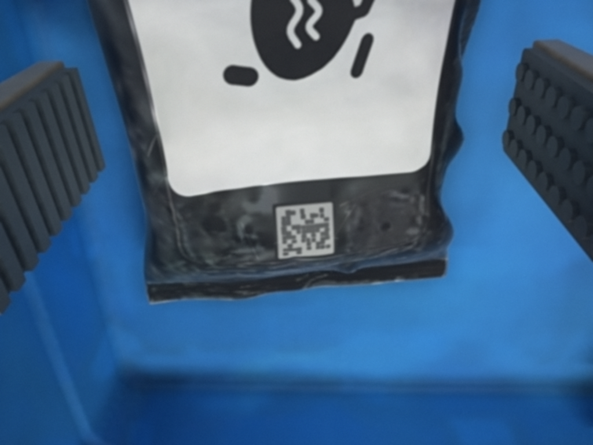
For this image, determine the depth of the spot at (363, 33). I need it in cm. Leave out the unit.
8.9
Checking: how far is the spot at (30, 37) from the spot at (577, 102)? I need it in cm. Leave out the unit.
11.6
distance camera the spot at (231, 126)
I need it in cm. Leave out the unit.
9.9
camera to the spot at (317, 392) distance pls
I need it in cm. Leave out the unit.
19.0
How far from the spot at (474, 95) is the spot at (363, 33)? I need it in cm. Leave out the unit.
5.1
Has the spot at (474, 95) got more than 5 cm of space between it and the camera?
Yes
Need to know if the spot at (30, 37) is further from the camera than the spot at (577, 102).
Yes
How far is the spot at (322, 10) from where the picture was taken? I need it in cm. Leave out the unit.
8.5
